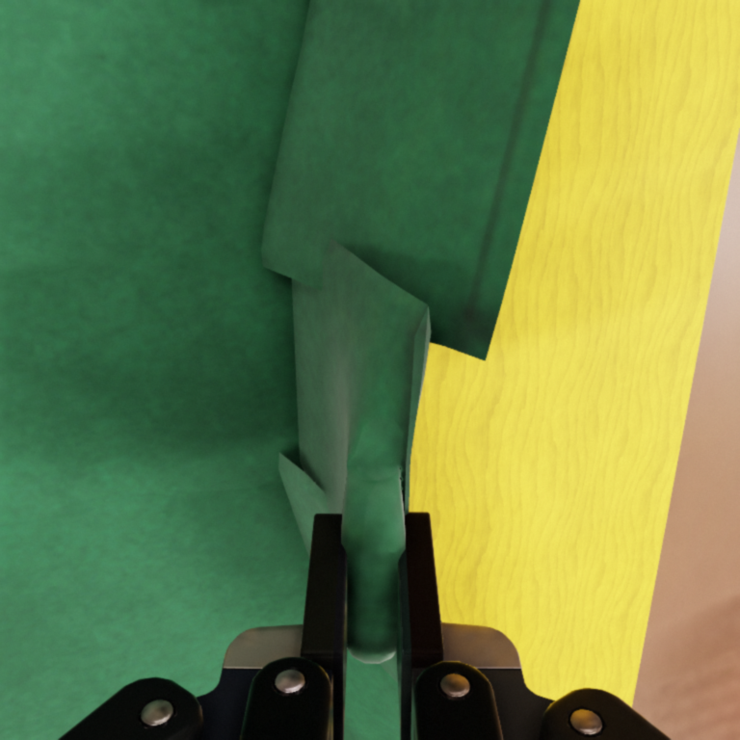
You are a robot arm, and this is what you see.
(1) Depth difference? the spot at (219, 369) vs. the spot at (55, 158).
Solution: about 34 mm
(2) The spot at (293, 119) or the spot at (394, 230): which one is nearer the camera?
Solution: the spot at (394, 230)
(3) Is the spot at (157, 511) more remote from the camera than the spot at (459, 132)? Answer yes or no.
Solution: yes
